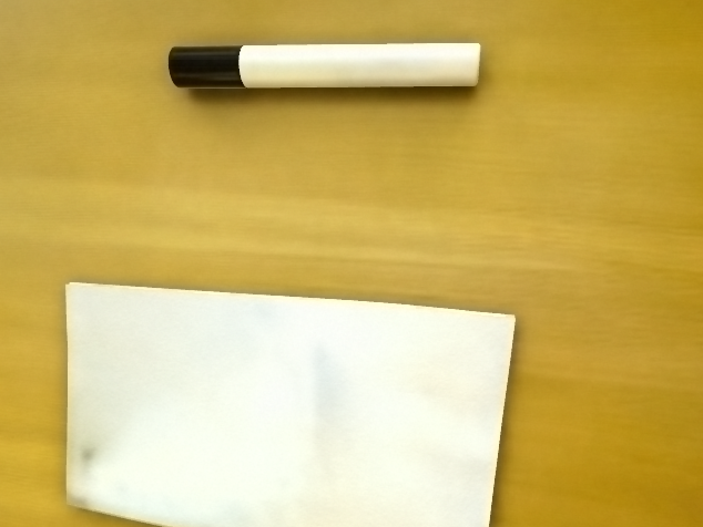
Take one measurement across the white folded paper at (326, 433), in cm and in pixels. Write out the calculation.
Real span ≈ 20.1 cm
Endpoints: (67, 401), (497, 455)
Span in pixels = √((497 − 67)² + (455 − 401)²) = 433 px
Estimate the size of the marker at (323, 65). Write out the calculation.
Real span ≈ 10.6 cm
Endpoints: (239, 66), (478, 64)
Span in pixels = √((478 − 239)² + (66 − 64)²) = 239 px
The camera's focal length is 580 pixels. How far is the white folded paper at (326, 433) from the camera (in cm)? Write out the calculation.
Depth = focal length × real span / span in pixels = 580 × 20.1 / 433 = 26.9 cm
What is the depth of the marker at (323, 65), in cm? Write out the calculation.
Depth = focal length × real span / span in pixels = 580 × 10.6 / 239 = 25.7 cm
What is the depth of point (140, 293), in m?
0.278
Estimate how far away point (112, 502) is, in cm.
27.2
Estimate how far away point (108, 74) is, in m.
0.298
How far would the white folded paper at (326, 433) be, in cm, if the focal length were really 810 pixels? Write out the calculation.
Depth = focal length × real span / span in pixels = 810 × 20.1 / 433 = 37.6 cm
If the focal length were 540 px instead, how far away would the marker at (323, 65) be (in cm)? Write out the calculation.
Depth = focal length × real span / span in pixels = 540 × 10.6 / 239 = 23.9 cm
